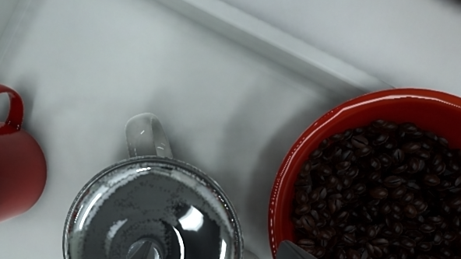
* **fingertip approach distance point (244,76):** 7 inches
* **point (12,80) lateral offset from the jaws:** left: 6 inches
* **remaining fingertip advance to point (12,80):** 7 inches
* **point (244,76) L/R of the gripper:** right
